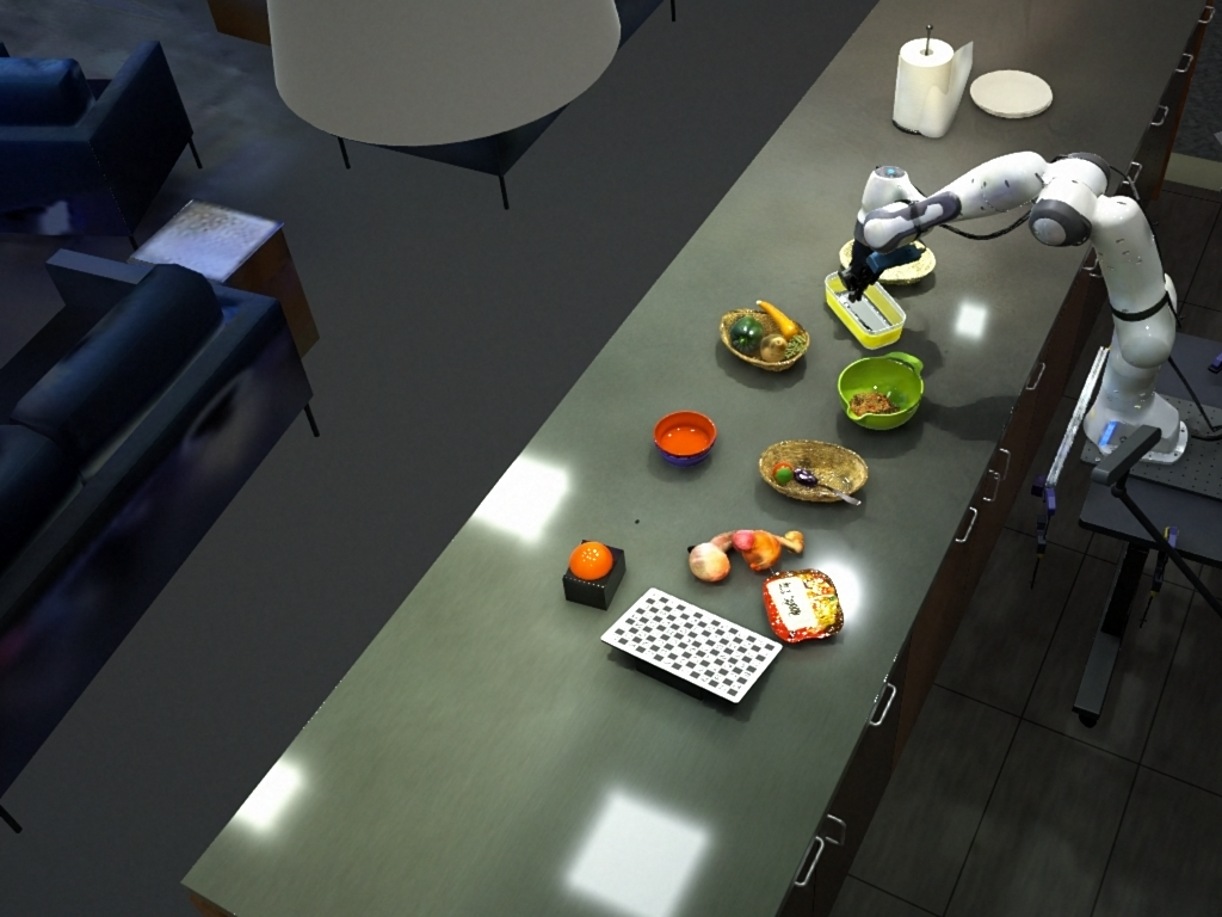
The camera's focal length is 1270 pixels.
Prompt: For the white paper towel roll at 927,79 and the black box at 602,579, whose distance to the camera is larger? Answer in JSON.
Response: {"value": "white paper towel roll"}

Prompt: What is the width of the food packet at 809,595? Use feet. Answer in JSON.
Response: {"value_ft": 0.5}

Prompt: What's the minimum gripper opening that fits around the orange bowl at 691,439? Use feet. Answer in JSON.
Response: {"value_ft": 0.5}

